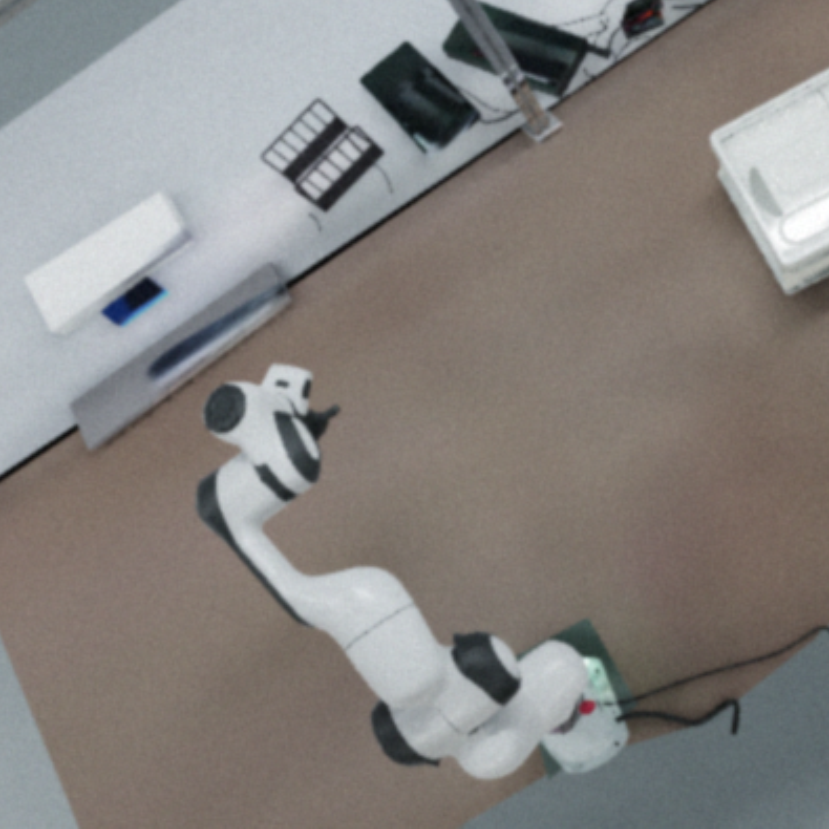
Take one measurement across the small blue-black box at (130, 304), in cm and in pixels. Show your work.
Real size ≈ 13.7 cm
Opposite edges: (110, 320), (159, 283)
Apparent size = √((159 - 110)² + (320 - 283)²) = 61 px
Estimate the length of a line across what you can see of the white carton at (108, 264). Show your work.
Real size ≈ 38.2 cm
Opposite edges: (40, 308), (182, 218)
Apparent size = √((182 - 40)² + (308 - 218)²) = 168 px
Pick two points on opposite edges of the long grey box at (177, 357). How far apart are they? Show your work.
Real size ≈ 55.1 cm
Opposite edges: (80, 427), (283, 282)
Apparent size = √((283 - 80)² + (427 - 282)²) = 249 px
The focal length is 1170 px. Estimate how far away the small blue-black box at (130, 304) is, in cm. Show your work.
Depth = focal length × real size / apparent size = 1170 × 13.7 / 61 = 262.8 cm
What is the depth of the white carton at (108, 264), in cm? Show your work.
Depth = focal length × real size / apparent size = 1170 × 38.2 / 168 = 266.0 cm
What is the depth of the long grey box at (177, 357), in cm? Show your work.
Depth = focal length × real size / apparent size = 1170 × 55.1 / 249 = 258.9 cm
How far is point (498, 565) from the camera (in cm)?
229.6
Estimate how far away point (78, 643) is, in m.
2.49
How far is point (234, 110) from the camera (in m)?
2.64
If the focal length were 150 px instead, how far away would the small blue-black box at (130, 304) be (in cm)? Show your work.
Depth = focal length × real size / apparent size = 150 × 13.7 / 61 = 33.7 cm
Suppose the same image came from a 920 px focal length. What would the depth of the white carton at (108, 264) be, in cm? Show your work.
Depth = focal length × real size / apparent size = 920 × 38.2 / 168 = 209.2 cm
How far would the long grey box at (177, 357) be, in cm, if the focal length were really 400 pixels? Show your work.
Depth = focal length × real size / apparent size = 400 × 55.1 / 249 = 88.5 cm
